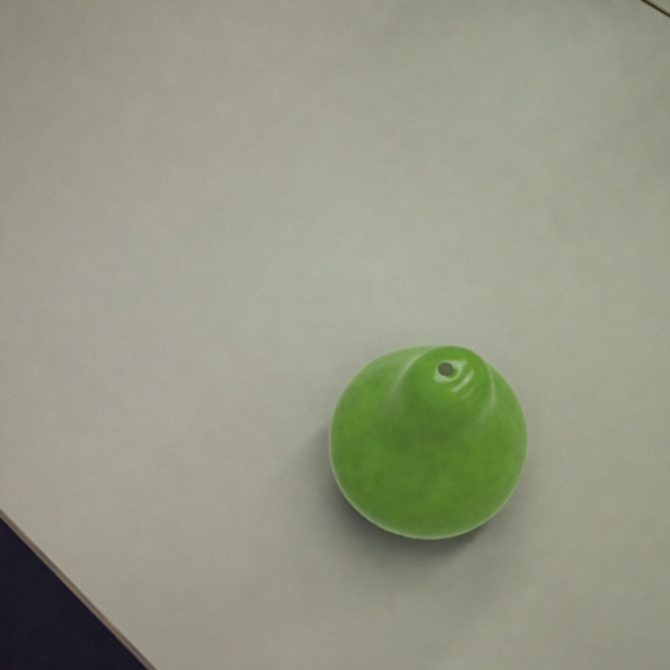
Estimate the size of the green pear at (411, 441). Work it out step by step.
Real size ~ 7.5 cm
Opposite edges: (329, 441), (527, 441)
Size in pixels = 527 - 329 = 198 px
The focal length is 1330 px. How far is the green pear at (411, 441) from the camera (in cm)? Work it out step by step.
Distance from the camera = focal length * real size / size in pixels = 1330 * 7.5 / 198 = 50.4 cm
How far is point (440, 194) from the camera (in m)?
0.617
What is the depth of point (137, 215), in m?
0.617
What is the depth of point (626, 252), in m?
0.596
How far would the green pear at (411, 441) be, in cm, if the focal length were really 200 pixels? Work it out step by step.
Distance from the camera = focal length * real size / size in pixels = 200 * 7.5 / 198 = 7.6 cm
